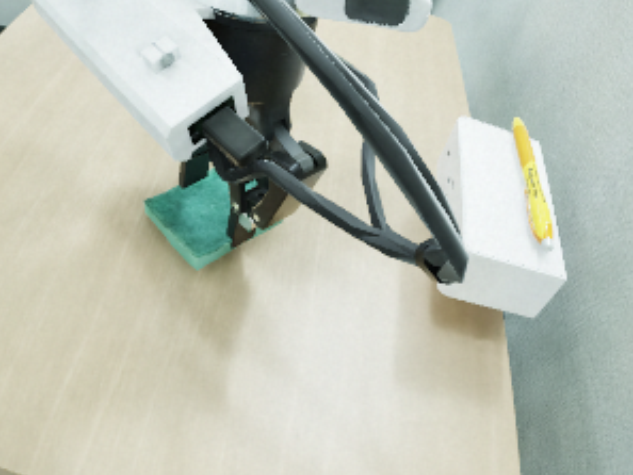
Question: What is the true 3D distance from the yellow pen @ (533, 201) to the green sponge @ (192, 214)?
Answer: As the crow flies, the yellow pen @ (533, 201) to the green sponge @ (192, 214) is 225 millimeters.

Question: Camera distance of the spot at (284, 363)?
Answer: The z-distance from the camera to the spot at (284, 363) is 354 millimeters.

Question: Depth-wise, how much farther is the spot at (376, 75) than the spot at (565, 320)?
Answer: The distance from the camera to the spot at (376, 75) exceeds that to the spot at (565, 320) by 108 millimeters.

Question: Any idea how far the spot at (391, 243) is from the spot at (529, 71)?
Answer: From the spot at (391, 243) to the spot at (529, 71) it is 599 millimeters.

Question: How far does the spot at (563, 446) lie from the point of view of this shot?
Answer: The z-distance from the camera to the spot at (563, 446) is 435 millimeters.

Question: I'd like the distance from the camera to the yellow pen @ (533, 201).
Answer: Along the camera's viewing axis, the yellow pen @ (533, 201) is 364 millimeters out.

